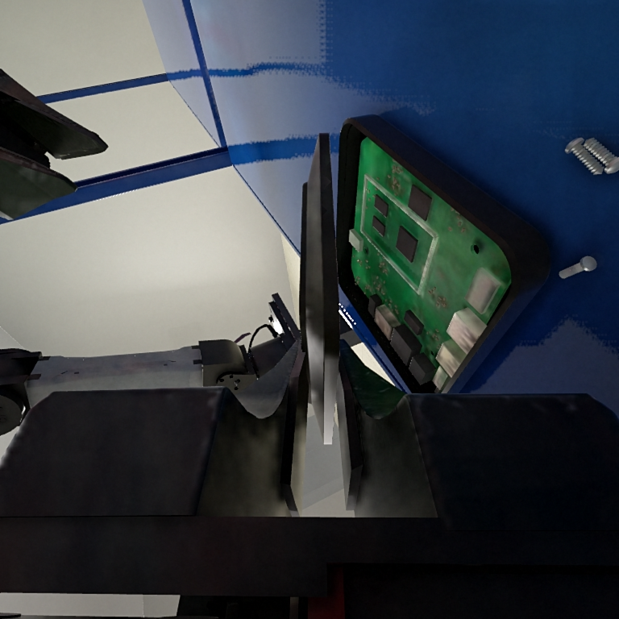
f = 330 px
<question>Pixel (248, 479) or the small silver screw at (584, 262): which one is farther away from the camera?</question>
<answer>small silver screw at (584, 262)</answer>
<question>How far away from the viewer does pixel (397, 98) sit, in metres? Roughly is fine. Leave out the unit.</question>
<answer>0.14</answer>
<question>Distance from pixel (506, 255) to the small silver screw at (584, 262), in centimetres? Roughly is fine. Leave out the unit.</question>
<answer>2</answer>
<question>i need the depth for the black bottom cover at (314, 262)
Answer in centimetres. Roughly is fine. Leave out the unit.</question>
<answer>10</answer>
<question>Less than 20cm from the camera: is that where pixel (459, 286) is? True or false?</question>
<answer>true</answer>
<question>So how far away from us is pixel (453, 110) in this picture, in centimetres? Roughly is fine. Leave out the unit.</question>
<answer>11</answer>
